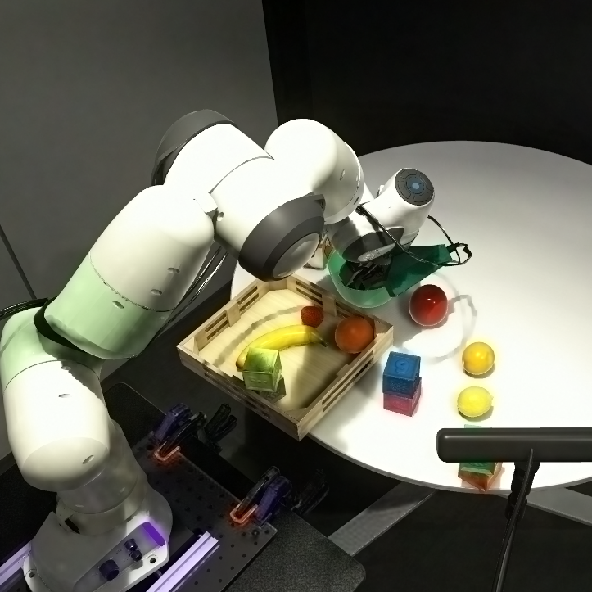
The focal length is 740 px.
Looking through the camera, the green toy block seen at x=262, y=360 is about 129 cm away.
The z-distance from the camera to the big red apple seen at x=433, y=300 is 141 cm.
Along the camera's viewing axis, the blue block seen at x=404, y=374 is 125 cm out.
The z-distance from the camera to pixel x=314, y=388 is 137 cm.
